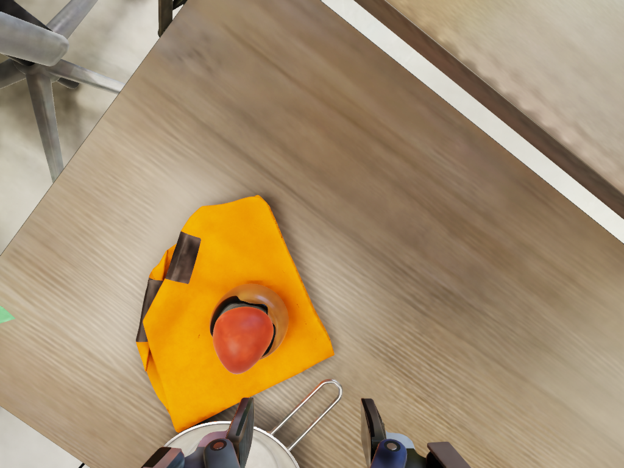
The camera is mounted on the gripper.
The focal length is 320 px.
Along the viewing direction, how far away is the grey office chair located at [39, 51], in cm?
The camera is 49.1 cm from the grey office chair located at [39, 51].
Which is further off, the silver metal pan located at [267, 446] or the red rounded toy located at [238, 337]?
I'd go with the silver metal pan.
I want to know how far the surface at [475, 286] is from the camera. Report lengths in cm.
Looks like 28.9 cm.
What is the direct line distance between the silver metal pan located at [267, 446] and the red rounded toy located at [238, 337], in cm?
Just about 14.7 cm.
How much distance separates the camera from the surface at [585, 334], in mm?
Roughly 293 mm from the viewpoint.
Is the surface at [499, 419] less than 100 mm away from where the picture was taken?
no
